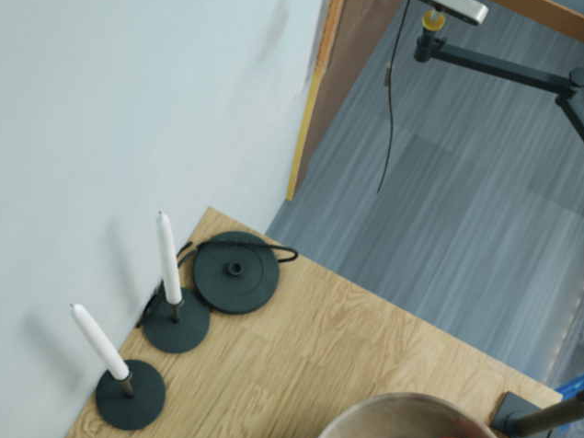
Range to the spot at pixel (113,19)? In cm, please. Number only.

70.0

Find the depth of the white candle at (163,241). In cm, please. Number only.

97.1

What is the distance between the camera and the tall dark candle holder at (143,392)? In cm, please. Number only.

130.3

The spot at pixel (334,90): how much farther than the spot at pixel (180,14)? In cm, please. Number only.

132.1

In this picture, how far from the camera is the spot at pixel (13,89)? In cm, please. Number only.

59.6

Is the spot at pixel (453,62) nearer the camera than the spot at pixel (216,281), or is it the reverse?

spot at pixel (453,62)

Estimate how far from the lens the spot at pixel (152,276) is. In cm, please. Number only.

129.9

